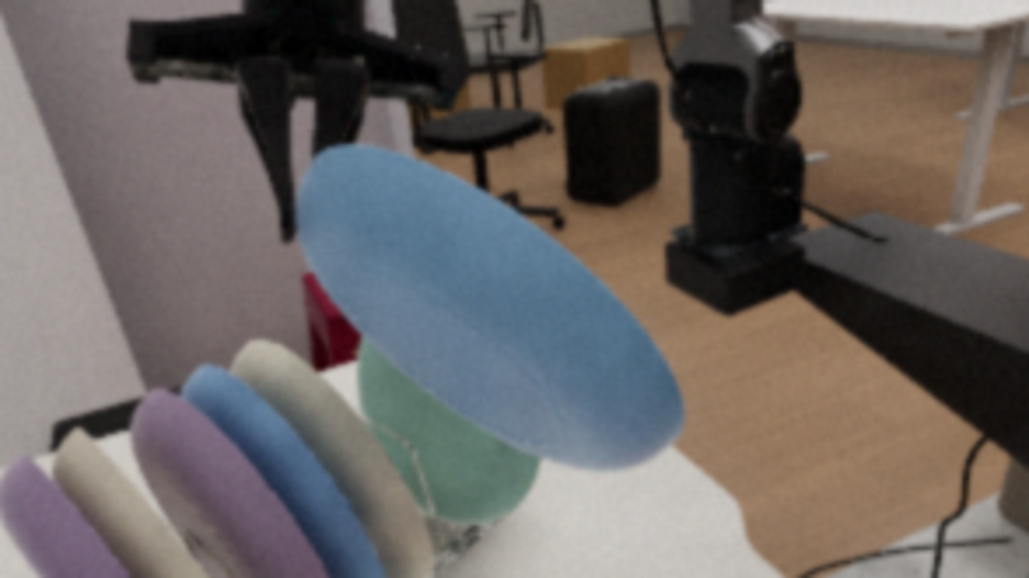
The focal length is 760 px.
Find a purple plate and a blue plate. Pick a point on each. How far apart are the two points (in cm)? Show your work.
Purple plate: pixel (246, 523), depth ≈ 38.6 cm
Blue plate: pixel (442, 243), depth ≈ 25.4 cm
Gap in the image plane ≈ 16.6 cm
Depth gap = 38.6 − 25.4 = 13.2 cm
Distance = √(gap in the image plane² + depth gap²) = √(16.6² + 13.2²) = 21.2 cm
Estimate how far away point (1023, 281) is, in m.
0.603
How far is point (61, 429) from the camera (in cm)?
110.6
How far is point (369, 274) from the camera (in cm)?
30.0
